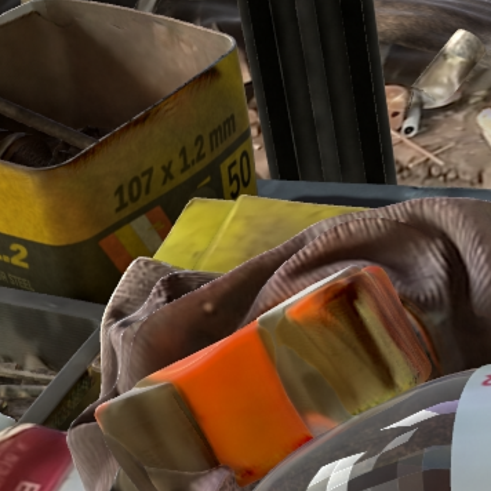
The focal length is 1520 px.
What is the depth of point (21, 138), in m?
0.728
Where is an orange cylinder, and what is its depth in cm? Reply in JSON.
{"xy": [290, 362], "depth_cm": 43.3}
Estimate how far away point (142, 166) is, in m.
0.651
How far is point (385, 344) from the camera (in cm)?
42.7
